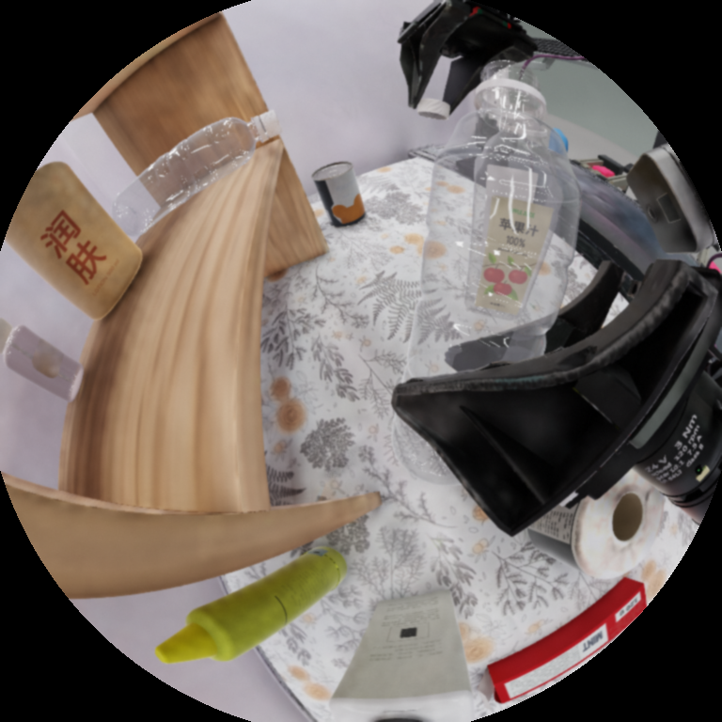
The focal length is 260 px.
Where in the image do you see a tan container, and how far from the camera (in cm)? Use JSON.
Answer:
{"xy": [92, 266], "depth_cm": 10.4}

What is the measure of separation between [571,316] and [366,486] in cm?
23.2

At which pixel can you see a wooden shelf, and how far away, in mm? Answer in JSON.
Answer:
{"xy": [164, 503], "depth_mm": 58}

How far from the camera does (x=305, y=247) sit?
396mm

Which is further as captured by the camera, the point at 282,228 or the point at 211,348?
the point at 282,228

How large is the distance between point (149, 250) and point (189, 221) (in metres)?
0.051

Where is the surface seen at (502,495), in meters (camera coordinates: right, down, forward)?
(0.055, 0.052, 0.081)

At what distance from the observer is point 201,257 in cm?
11.5

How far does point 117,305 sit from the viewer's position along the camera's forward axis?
5.28 inches

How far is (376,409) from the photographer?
280 millimetres

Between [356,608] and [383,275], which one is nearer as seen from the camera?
[356,608]

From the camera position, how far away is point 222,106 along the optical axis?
0.167 meters

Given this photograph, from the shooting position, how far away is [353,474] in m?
0.254

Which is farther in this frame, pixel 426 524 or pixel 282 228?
pixel 282 228

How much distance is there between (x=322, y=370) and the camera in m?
0.317

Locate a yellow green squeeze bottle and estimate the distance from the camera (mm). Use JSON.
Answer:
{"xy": [241, 614], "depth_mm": 78}

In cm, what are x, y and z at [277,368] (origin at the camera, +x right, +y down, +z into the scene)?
(-11.1, 1.1, 33.4)

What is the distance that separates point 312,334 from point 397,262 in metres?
0.166

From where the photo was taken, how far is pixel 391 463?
250 millimetres

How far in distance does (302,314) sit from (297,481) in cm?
22.8

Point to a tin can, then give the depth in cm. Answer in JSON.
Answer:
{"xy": [334, 185], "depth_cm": 35.9}
